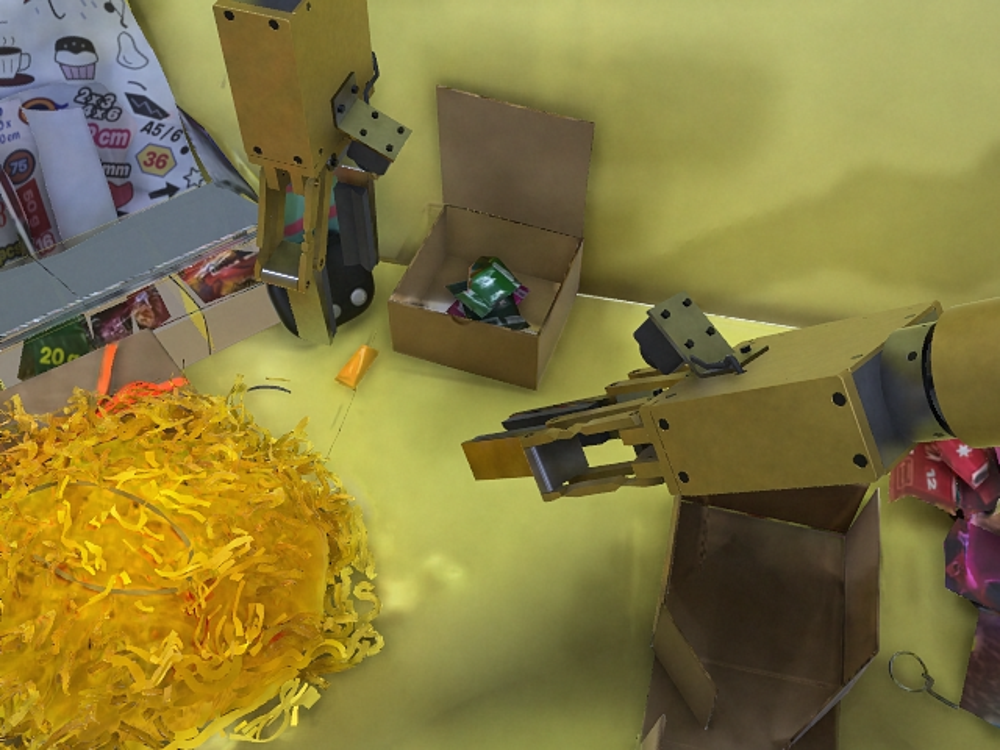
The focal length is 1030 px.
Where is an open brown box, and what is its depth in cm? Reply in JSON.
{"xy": [482, 153], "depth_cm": 72.1}
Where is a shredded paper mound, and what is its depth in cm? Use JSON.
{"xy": [230, 666], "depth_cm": 52.4}
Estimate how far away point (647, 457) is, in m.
0.43
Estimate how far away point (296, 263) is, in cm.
58.4
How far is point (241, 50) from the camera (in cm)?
49.3
